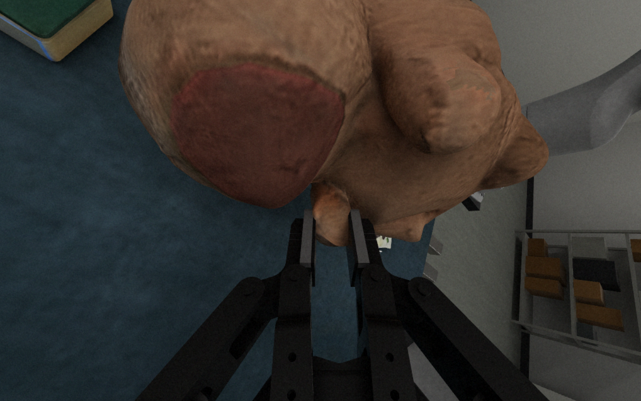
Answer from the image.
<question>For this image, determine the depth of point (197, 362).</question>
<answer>7.3 centimetres.</answer>
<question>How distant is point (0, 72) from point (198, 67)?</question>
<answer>22.7 centimetres.</answer>
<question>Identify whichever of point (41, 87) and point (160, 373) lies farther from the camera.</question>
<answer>Point (41, 87).</answer>
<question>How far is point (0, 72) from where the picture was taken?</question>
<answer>16.3 centimetres.</answer>
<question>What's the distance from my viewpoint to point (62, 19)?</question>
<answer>16.2 centimetres.</answer>
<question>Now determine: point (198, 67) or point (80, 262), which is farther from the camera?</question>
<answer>Point (80, 262).</answer>
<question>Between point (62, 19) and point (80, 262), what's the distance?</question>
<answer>17.8 centimetres.</answer>
